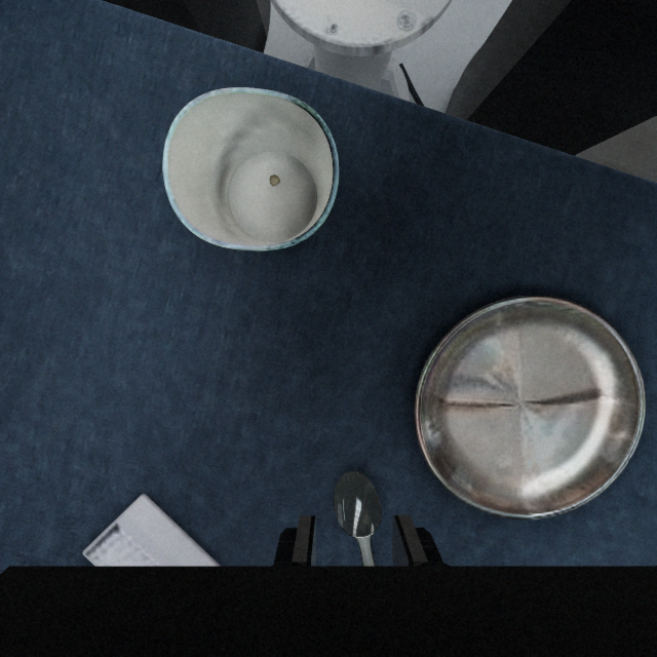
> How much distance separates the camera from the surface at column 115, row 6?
Roughly 0.290 m
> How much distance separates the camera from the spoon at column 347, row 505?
Roughly 0.319 m
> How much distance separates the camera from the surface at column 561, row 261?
Roughly 0.302 m
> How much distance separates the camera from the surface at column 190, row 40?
Roughly 0.290 m
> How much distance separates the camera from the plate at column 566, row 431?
Roughly 0.314 m
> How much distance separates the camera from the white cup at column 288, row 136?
Roughly 0.257 m
